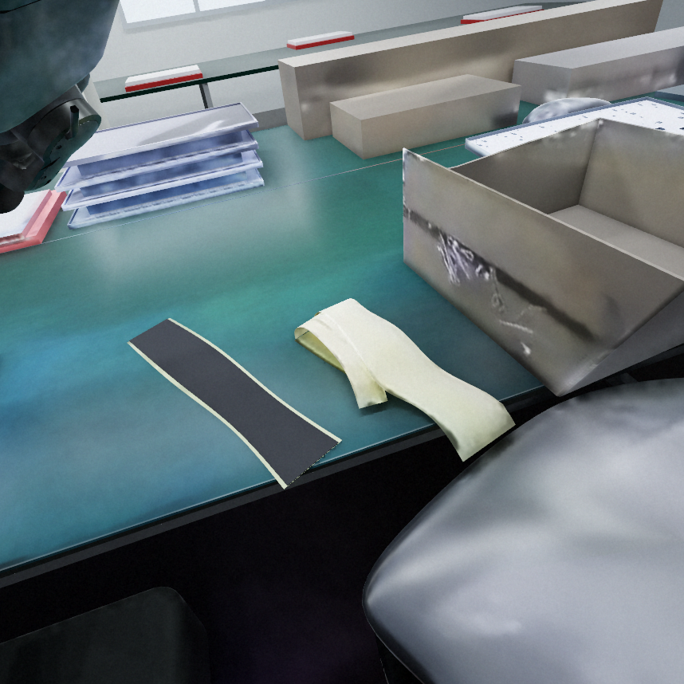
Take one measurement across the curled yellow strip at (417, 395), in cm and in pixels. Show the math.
Physical size ≈ 28.8 cm
Endpoints: (311, 318), (485, 445)
Apparent size = √((485 - 311)² + (445 - 318)²) = 215 px
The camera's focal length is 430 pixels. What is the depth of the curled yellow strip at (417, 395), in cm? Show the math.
Depth = focal length × physical size / apparent size = 430 × 28.8 / 215 = 57.6 cm
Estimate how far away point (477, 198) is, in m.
0.553
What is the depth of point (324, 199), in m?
1.107
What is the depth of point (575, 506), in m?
0.457
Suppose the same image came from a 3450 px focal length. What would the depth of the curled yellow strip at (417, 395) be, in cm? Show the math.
Depth = focal length × physical size / apparent size = 3450 × 28.8 / 215 = 462.1 cm
